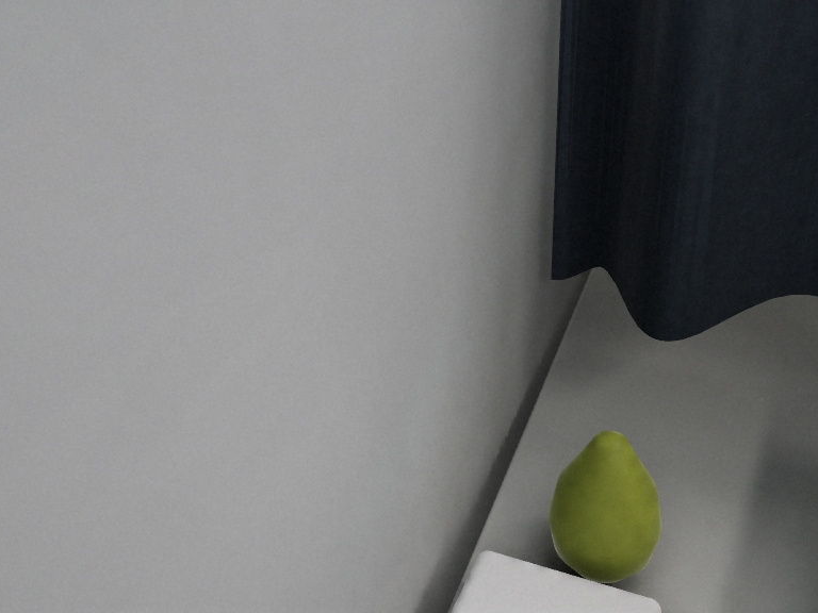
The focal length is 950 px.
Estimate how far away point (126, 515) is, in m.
0.13
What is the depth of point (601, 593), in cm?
23.6
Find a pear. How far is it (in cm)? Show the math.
Location: (614, 518)
Edges: (563, 468), (651, 556)
Apparent size = √((651 - 563)² + (556 - 468)²) = 124 px
Physical size ≈ 3.1 cm
Distance from the camera = focal length × physical size / apparent size = 950 × 3.1 / 124 = 23.8 cm
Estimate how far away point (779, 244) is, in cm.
28.9
